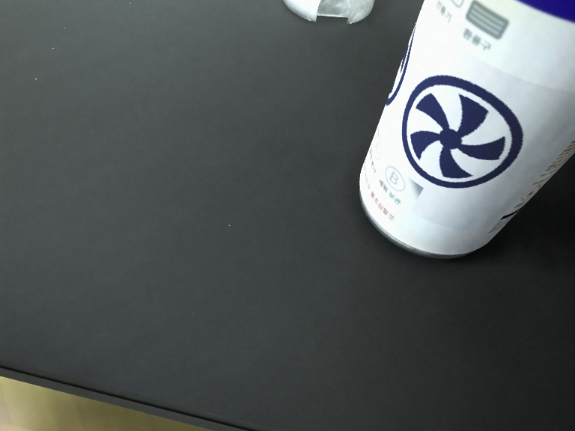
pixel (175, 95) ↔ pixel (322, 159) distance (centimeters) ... 8
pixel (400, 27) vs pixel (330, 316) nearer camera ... pixel (330, 316)
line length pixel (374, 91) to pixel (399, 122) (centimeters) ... 9
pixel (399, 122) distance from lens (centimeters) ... 13
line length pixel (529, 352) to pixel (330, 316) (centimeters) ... 7
